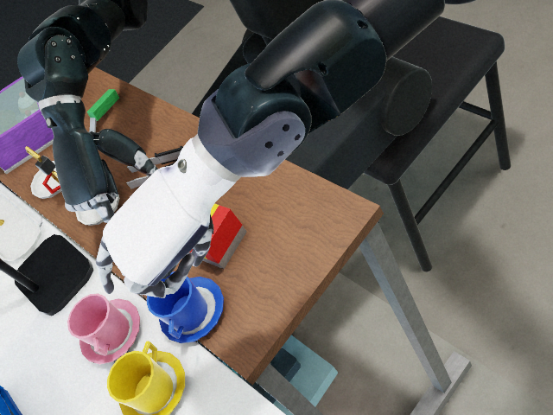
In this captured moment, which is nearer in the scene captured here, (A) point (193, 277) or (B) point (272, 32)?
(A) point (193, 277)

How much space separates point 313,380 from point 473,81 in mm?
746

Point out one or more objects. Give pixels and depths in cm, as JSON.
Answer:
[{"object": "plate", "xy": [41, 186], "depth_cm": 110.8}, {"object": "black stand", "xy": [53, 290], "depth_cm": 95.6}, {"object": "yellow cup", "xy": [131, 385], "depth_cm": 81.0}, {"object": "pink cup", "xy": [110, 322], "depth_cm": 83.3}]

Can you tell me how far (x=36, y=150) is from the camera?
45.67 inches

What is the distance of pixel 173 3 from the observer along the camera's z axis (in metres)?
2.62

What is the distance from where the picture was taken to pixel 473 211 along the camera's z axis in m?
1.64

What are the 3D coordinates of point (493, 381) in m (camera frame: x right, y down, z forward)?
(0.464, 0.372, 1.397)

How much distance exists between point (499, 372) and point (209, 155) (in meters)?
1.09

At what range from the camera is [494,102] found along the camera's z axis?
146.1 cm

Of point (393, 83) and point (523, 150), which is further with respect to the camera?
point (523, 150)

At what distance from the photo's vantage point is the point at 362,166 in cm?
123.6

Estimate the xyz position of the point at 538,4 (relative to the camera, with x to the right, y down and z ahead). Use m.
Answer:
(0.771, -0.596, 1.924)

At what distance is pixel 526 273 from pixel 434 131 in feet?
1.49

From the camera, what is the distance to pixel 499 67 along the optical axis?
6.068 ft

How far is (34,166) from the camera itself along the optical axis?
1150 mm

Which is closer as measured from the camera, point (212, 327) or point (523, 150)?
point (212, 327)

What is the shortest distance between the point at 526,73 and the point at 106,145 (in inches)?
53.08

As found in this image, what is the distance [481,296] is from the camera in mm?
1507
